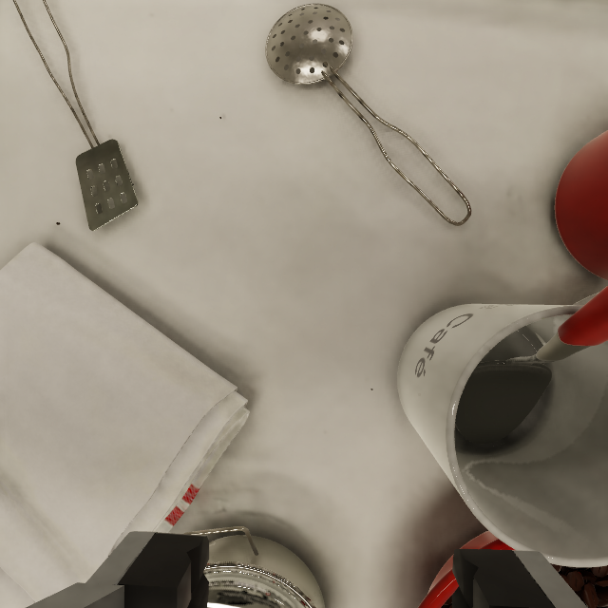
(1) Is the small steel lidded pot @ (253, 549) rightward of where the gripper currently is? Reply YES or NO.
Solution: NO
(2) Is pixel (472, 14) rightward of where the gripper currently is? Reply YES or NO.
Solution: YES
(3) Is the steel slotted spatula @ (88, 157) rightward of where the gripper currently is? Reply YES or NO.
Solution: NO
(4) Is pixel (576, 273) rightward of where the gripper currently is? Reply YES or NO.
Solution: YES
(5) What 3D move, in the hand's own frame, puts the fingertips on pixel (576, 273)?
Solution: right 13.0 cm, up 6.7 cm, forward 14.7 cm
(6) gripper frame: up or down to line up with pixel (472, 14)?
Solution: up
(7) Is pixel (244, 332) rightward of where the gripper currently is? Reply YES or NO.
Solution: NO
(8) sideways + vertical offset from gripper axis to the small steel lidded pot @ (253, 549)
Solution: left 3.7 cm, down 7.0 cm
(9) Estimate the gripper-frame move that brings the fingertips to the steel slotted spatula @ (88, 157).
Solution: left 13.1 cm, up 13.1 cm, forward 14.3 cm
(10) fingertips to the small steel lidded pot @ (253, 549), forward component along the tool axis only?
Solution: 12.1 cm
